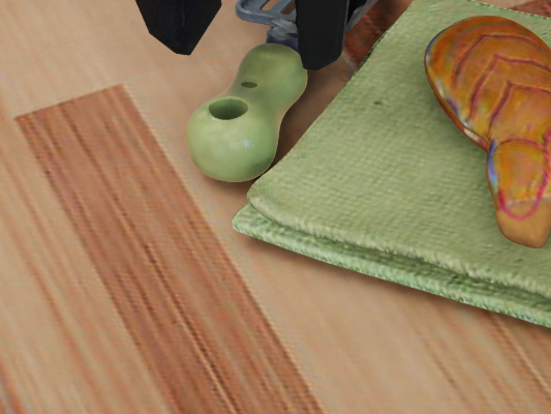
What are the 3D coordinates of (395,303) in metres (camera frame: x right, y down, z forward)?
(0.029, 0.023, 0.493)

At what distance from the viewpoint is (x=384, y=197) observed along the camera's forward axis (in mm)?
509

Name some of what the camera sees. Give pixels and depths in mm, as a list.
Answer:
- green handled utensil (223, 140): 517 mm

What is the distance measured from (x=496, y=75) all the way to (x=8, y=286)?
132 mm

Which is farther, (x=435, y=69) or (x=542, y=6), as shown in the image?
(x=542, y=6)

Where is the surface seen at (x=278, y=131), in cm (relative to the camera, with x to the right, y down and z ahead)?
(0.1, -1.9, 53.0)

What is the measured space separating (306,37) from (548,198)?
0.237 feet

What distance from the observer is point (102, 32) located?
582 mm

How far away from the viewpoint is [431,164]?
51.8 centimetres

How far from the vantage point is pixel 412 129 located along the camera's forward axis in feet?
1.734

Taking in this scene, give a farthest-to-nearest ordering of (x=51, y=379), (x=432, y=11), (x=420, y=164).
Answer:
1. (x=432, y=11)
2. (x=420, y=164)
3. (x=51, y=379)

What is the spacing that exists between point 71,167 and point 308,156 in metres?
0.064

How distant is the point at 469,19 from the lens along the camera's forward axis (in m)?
0.533

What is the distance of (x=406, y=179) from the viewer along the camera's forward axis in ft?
1.687

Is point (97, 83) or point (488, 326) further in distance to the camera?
point (97, 83)

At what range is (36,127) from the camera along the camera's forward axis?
1.813 feet

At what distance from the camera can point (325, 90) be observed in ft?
1.822

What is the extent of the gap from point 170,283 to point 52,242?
3.5 centimetres
